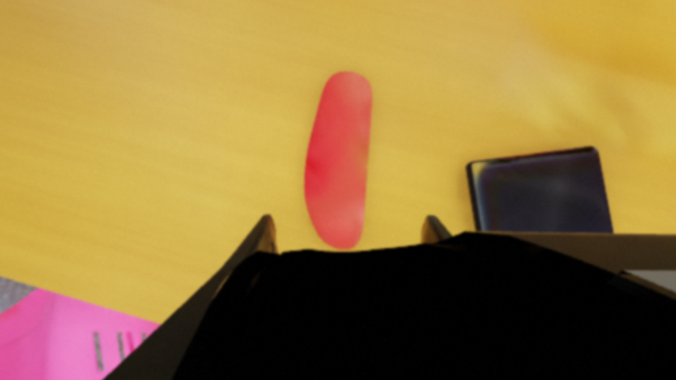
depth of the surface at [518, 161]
About 149 mm
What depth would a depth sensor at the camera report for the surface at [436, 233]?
About 108 mm
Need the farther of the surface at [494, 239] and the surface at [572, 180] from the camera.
The surface at [572, 180]
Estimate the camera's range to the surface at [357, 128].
About 160 mm
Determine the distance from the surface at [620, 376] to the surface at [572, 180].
About 173 mm
